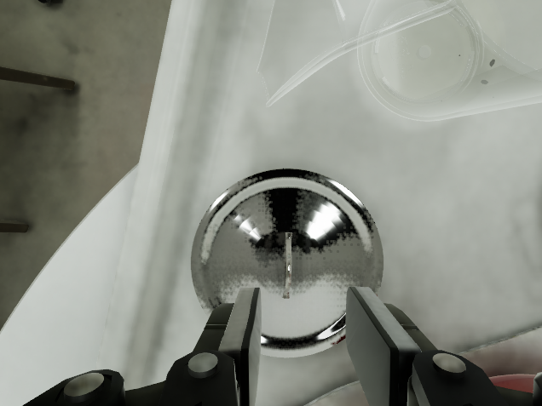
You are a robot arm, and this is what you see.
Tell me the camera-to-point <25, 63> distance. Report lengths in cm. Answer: About 85.9 cm from the camera.
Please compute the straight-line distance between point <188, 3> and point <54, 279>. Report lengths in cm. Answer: Roughly 15.7 cm in a straight line.
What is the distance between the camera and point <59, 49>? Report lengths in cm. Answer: Around 85.3 cm.
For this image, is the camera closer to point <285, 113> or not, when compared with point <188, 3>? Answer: no
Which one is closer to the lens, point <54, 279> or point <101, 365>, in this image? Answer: Point <101, 365> is the nearer one.
